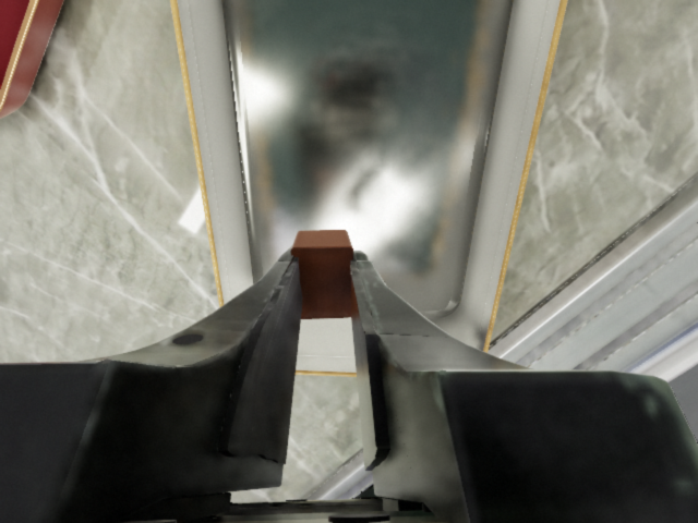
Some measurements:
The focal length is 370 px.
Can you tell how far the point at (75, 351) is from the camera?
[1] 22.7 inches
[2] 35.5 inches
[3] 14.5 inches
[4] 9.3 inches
4

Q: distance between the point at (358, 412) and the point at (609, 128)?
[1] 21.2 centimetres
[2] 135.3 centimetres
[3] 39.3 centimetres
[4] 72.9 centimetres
1

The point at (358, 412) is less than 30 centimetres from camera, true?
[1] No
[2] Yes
2

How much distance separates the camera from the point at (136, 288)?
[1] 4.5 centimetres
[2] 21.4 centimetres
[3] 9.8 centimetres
2

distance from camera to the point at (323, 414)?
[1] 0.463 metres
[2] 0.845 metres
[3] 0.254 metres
3

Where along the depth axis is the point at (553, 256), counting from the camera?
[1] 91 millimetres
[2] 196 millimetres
2

